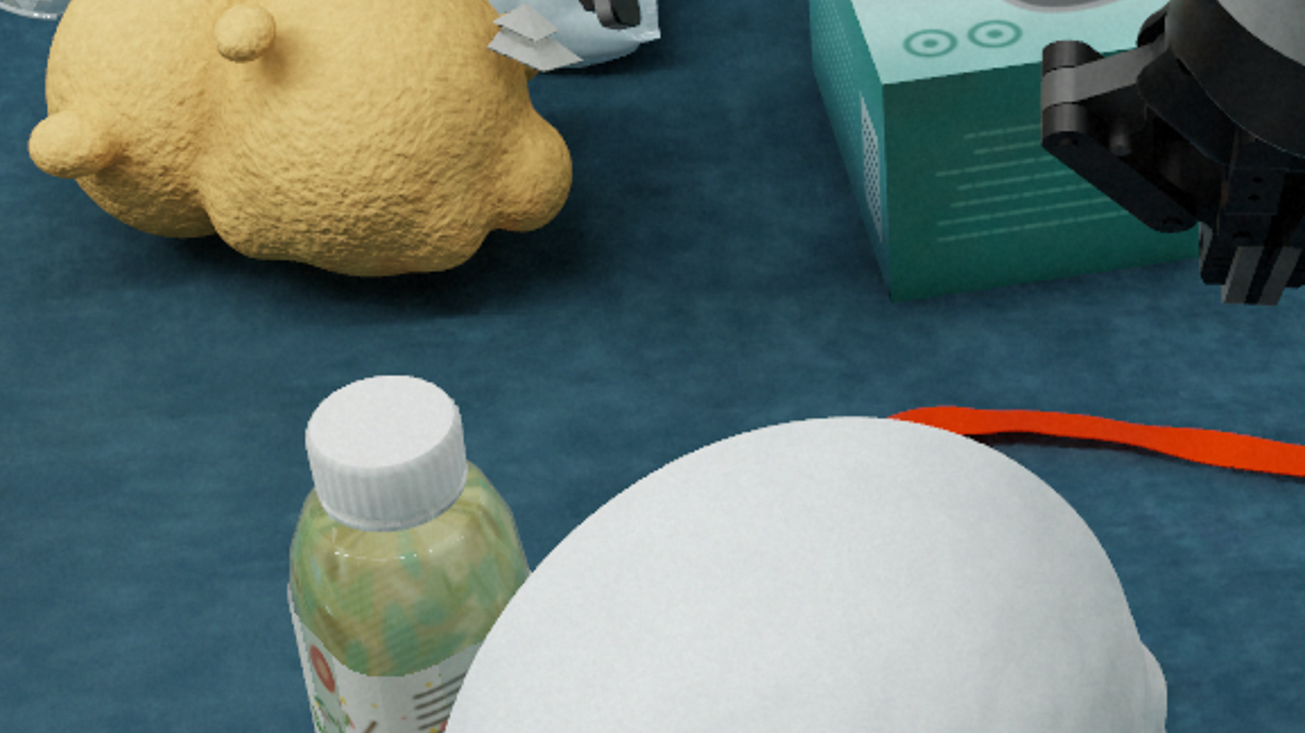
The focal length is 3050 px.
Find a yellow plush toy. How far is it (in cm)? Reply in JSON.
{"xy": [401, 123], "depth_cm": 107.1}
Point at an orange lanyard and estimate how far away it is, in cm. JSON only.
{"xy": [1233, 455], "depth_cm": 101.7}
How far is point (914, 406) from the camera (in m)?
1.059
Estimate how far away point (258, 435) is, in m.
1.081
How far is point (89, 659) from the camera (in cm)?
99.6
